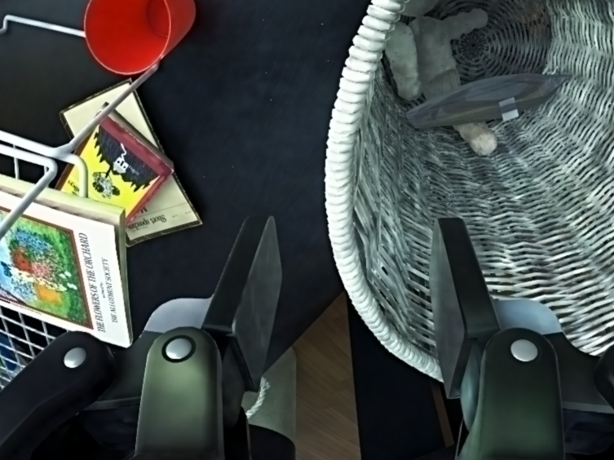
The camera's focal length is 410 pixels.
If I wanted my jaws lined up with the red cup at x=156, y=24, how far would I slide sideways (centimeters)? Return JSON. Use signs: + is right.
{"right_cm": -19.7}
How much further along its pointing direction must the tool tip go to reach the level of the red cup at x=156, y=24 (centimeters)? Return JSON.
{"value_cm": 29.0}
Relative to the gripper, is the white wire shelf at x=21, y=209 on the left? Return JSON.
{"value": true}
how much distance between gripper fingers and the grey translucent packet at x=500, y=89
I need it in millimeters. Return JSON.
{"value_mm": 269}
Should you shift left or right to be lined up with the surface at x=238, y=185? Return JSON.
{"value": "left"}
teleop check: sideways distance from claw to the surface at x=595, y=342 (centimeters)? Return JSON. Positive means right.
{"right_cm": 14.7}
